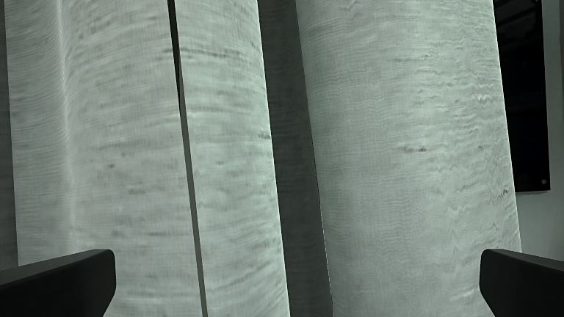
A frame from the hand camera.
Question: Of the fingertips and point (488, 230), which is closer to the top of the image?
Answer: Point (488, 230).

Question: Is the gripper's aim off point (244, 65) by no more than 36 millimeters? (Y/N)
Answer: N.

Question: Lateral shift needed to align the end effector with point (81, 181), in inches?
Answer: left: 3.3

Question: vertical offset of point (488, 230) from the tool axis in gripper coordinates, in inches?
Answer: down: 1.2

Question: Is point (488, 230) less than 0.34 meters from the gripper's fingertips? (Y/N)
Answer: Y.

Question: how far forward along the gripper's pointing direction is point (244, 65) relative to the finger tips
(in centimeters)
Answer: 6.5

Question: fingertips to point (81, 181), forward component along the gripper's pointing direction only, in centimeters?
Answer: 6.2

